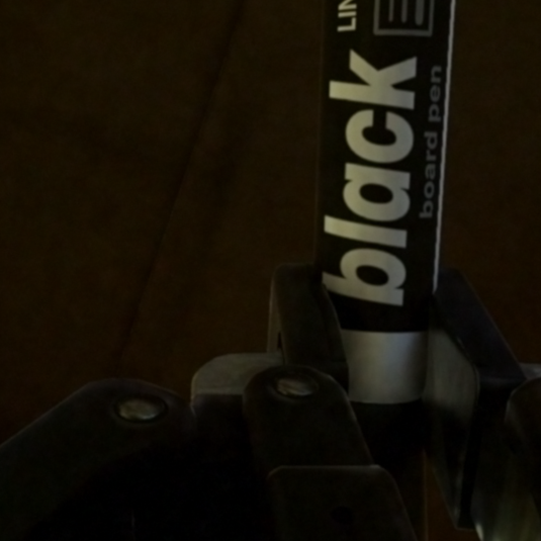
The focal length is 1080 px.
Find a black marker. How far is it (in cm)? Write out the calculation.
Location: (389, 21)
Endpoints: (320, 66), (449, 73)
Size in pixels = √((449 - 320)² + (73 - 66)²) = 129 px
Actual size ≈ 1.7 cm
Depth = focal length · actual size / size in pixels = 1080 · 1.7 / 129 = 14.2 cm
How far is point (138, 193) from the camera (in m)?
0.434
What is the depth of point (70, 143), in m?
0.428
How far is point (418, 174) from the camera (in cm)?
14.6
